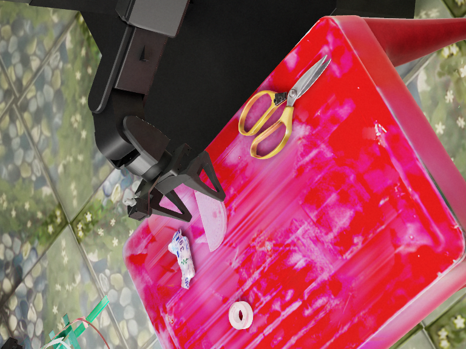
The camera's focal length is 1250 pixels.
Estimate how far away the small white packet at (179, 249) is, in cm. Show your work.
Real size ≈ 8.2 cm
Edges: (174, 233), (190, 278)
Size in the image = √((190 − 174)² + (278 − 233)²) = 48 px
Distance from the camera = focal length × real size ÷ size in the image = 1250 × 8.2 ÷ 48 = 213.5 cm
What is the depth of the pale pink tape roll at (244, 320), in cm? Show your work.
Real size ≈ 4.2 cm
Edges: (240, 301), (240, 329)
Size in the image = 329 − 301 = 28 px
Distance from the camera = focal length × real size ÷ size in the image = 1250 × 4.2 ÷ 28 = 187.5 cm
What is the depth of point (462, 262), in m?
1.637
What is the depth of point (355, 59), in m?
1.769
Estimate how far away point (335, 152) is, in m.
1.796
